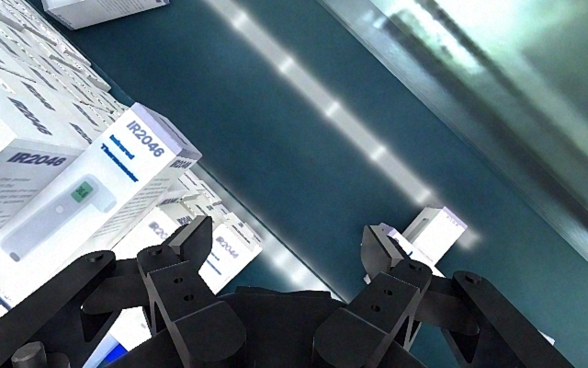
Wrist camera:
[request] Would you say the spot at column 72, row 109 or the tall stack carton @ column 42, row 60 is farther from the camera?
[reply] The tall stack carton @ column 42, row 60.
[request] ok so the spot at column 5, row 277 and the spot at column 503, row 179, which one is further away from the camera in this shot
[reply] The spot at column 503, row 179.
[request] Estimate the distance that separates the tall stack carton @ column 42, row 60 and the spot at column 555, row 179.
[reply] 759 millimeters.
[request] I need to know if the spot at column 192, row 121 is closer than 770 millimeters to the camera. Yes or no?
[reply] Yes.
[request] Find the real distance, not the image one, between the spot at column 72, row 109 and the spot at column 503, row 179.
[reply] 610 millimeters.
